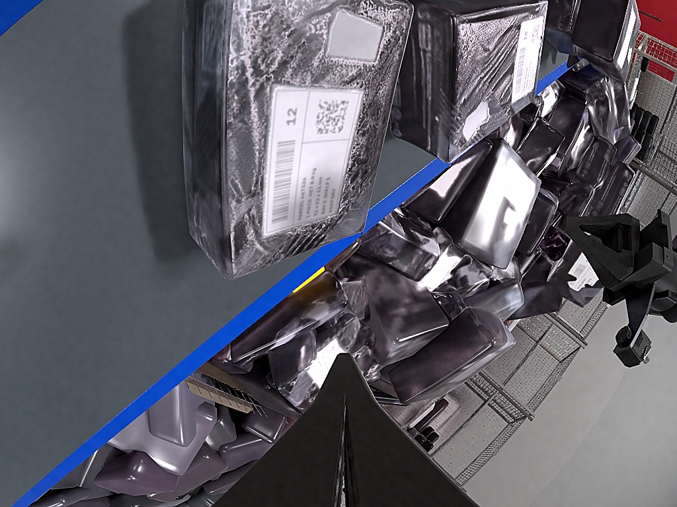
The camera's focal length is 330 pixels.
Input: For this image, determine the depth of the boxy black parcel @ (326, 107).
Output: I'd say 28.0 cm.
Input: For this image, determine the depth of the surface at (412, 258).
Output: I'd say 76.3 cm.
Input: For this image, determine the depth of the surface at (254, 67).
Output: I'd say 21.1 cm.
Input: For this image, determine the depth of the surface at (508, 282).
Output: I'd say 91.4 cm.
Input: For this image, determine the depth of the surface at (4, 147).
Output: I'd say 17.9 cm.
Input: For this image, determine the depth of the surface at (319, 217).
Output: I'd say 36.4 cm.
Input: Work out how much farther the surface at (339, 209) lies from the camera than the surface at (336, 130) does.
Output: It's 7.4 cm farther away.
